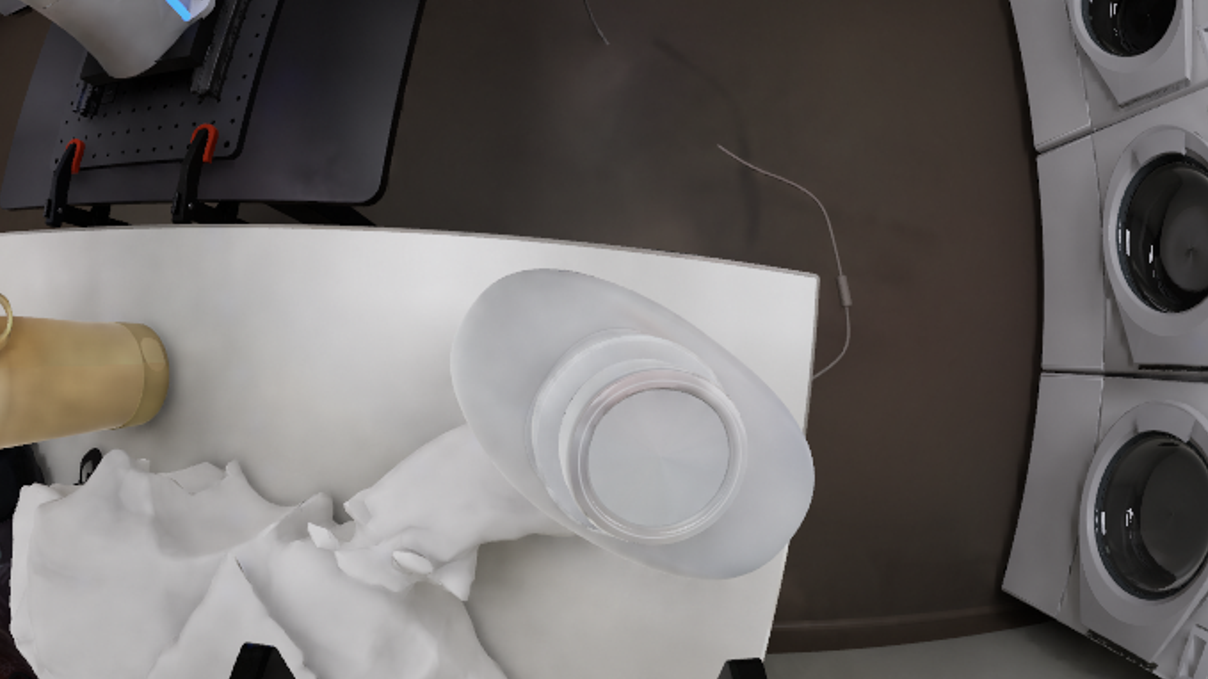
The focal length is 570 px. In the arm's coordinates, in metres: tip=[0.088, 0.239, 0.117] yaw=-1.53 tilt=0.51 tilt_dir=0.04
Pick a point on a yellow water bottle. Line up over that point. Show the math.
Yellow water bottle: at (11, 356)
Spot straight below the gripper: (528, 492)
Error right in the image ≈ -0.332 m
Error up in the image ≈ 0.062 m
Image right, in the arm's axes = (cos(yaw), sin(yaw)) = (cos(-1.53), sin(-1.53)) = (0.041, -0.999)
Image up, in the arm's axes = (-sin(yaw), cos(yaw)) = (0.999, 0.041)
Move = error right × image right + error up × image up = -0.332 × (0.041, -0.999) + 0.062 × (0.999, 0.041) = (0.048, 0.334) m
Goal = tip + move = (0.088, 0.239) + (0.048, 0.334) = (0.136, 0.573) m
Length of the move = √(0.048² + 0.334²) = 0.337 m
Lined up already (within 0.02 m)? 0.337 ≥ 0.02, so no
